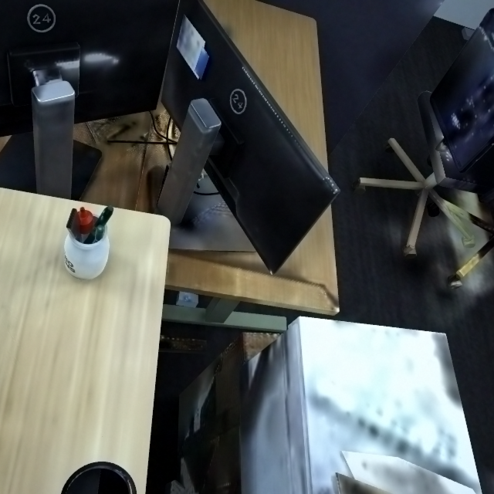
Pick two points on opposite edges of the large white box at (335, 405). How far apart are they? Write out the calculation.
Actual size ≈ 44.4 cm
Edge pixels: (240, 405), (461, 405)
Apparent size = 461 - 240 = 221 px
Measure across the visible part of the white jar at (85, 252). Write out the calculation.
Actual size ≈ 6.4 cm
Edge pixels: (64, 255), (108, 250)
Apparent size = sqrt((108 - 64)^2 + (255 - 250)^2) = 44 px
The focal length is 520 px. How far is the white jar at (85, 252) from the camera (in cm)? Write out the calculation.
Distance from the camera = focal length * actual size / apparent size = 520 * 6.4 / 44 = 75.6 cm
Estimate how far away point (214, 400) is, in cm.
138.4
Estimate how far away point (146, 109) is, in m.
1.196
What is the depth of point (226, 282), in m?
1.202
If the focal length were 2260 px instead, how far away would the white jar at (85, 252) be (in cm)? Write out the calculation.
Distance from the camera = focal length * actual size / apparent size = 2260 * 6.4 / 44 = 328.7 cm
